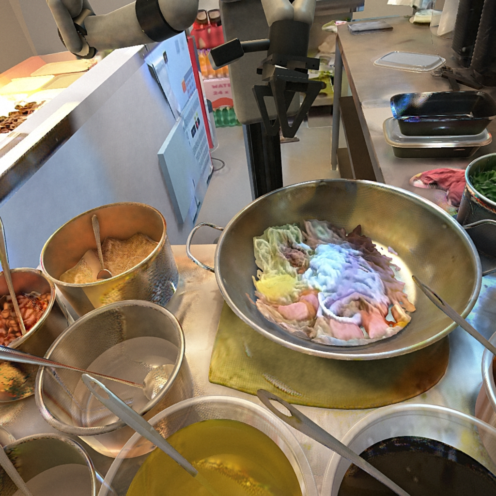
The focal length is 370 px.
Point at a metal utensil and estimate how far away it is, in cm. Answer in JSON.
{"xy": [19, 355], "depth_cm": 38.5}
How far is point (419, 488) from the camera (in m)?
0.32
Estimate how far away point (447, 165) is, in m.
0.76
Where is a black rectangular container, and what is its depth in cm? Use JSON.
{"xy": [425, 110], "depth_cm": 81.9}
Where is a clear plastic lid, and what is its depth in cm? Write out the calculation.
Position in the image: (415, 65)
Endpoints: (380, 57), (441, 65)
Apparent span = sqrt((441 - 380)**2 + (65 - 57)**2) = 62 px
True span ~ 19.6 cm
Depth = focal length * true span / apparent span = 370 * 19.6 / 62 = 117.0 cm
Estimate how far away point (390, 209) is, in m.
0.60
